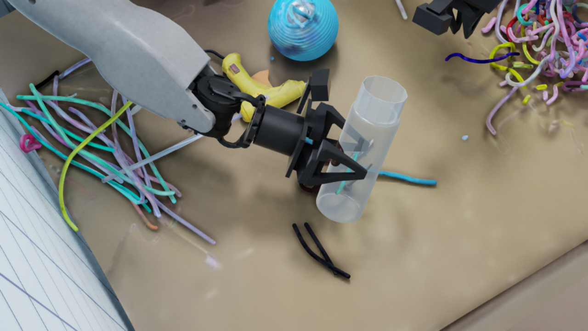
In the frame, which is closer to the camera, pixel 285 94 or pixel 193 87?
pixel 193 87

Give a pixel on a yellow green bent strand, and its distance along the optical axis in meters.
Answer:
(63, 171), 1.553 meters

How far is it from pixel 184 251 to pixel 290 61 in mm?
330

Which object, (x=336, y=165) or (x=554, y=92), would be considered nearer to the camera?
(x=336, y=165)

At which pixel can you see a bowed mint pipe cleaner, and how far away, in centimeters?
(65, 98), 159.2 centimeters

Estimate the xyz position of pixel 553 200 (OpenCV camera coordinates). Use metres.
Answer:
(0.376, 0.051, 1.563)

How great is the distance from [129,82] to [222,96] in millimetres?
122

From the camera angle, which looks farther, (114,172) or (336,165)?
(114,172)

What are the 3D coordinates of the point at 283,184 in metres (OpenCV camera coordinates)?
(-0.015, 0.028, 1.567)

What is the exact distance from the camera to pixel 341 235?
1.54 m

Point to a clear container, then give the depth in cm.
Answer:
(373, 142), 141.2 cm

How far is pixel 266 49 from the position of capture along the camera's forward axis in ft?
5.35

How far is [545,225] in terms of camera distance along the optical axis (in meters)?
1.55

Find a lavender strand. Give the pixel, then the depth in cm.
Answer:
[138, 158], 156.4 cm

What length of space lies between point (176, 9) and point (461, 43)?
0.44m

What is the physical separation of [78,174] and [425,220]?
0.51 meters

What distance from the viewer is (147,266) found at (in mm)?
1529

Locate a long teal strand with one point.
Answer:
[35,135]

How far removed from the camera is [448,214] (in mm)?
1555

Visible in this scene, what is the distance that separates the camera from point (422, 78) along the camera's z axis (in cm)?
161.8

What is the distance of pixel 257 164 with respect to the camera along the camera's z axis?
1575 mm

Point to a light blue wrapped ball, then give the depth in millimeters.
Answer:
[304, 41], 1542 millimeters

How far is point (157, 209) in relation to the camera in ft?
5.02
